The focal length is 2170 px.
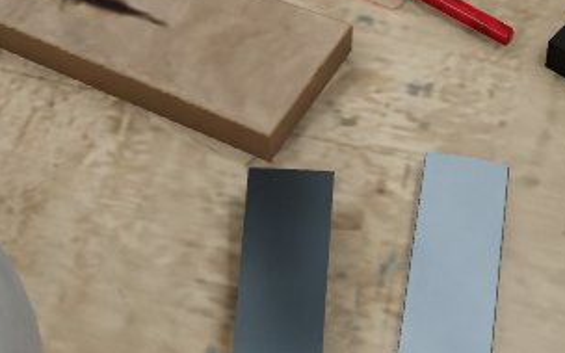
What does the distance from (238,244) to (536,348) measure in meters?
0.130

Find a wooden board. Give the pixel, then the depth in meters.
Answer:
(233, 93), 0.929 meters

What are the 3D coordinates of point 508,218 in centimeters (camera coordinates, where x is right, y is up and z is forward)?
(9.5, -1.8, 90.6)

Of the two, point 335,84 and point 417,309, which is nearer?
point 417,309

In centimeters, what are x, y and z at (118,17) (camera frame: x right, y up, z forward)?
(-7.3, 7.0, 95.8)

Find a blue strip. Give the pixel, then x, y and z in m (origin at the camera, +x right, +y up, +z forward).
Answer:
(452,309), at (0.068, -0.053, 0.871)

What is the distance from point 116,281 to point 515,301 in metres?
0.163

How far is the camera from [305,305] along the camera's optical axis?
0.850 meters

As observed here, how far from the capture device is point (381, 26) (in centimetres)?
97.8

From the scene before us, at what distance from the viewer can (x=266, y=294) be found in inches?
33.61

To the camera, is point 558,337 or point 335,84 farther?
point 335,84

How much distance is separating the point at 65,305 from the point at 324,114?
0.148 meters

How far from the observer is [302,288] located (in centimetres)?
85.4

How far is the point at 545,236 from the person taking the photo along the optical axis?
2.952 feet

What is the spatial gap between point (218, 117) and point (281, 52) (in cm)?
4.5

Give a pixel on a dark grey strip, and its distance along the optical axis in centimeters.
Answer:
[272, 352], 84.0 centimeters

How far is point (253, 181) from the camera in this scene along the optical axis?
2.890 ft

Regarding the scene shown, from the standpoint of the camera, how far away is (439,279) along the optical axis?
88.1cm

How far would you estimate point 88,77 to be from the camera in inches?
37.41
